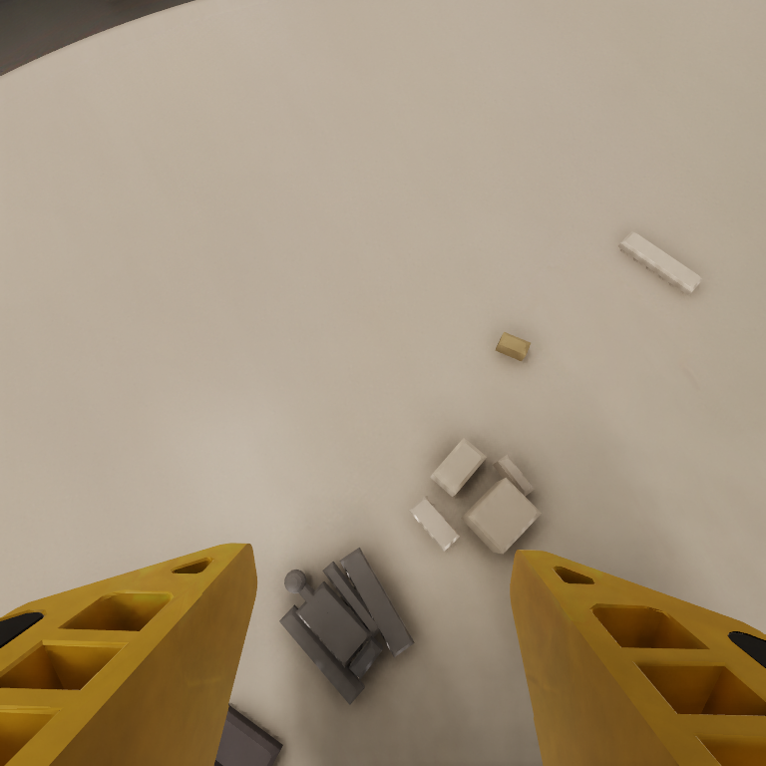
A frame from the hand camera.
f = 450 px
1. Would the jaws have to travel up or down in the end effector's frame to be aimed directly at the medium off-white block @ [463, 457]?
down
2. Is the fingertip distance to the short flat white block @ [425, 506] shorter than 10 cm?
Yes.
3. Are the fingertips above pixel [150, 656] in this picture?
Yes.
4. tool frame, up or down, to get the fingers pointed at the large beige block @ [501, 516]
down
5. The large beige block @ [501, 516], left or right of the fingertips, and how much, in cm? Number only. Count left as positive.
-3.7
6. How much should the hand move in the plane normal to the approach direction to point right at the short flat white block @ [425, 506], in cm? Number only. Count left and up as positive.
[-1.4, -3.2]
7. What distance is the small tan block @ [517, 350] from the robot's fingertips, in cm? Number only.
10.6
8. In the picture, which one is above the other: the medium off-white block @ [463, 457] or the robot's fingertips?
The medium off-white block @ [463, 457].
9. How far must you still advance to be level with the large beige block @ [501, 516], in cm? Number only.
4.4
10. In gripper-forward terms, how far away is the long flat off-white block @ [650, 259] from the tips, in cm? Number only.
12.4
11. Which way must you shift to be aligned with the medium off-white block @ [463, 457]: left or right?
right
